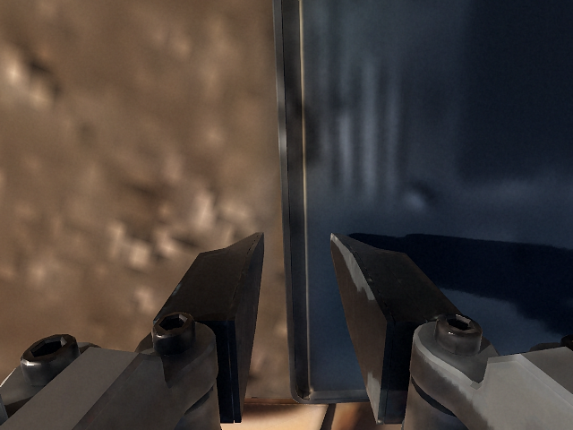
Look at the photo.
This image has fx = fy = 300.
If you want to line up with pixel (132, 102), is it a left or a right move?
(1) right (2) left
2
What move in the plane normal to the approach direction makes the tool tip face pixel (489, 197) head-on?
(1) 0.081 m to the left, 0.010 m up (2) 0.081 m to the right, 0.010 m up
2
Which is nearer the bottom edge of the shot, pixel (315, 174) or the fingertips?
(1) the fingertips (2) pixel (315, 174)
1
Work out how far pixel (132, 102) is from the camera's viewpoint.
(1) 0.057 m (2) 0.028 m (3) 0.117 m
3
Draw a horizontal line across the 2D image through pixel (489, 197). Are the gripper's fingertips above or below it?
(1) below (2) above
1
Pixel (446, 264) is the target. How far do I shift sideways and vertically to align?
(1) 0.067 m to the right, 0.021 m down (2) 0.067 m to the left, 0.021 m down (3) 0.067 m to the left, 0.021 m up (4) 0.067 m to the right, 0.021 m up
1
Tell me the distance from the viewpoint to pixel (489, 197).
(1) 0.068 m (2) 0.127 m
2
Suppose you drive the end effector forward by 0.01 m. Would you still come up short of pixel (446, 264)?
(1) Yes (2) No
1
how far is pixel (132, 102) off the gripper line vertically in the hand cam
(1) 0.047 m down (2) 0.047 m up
2
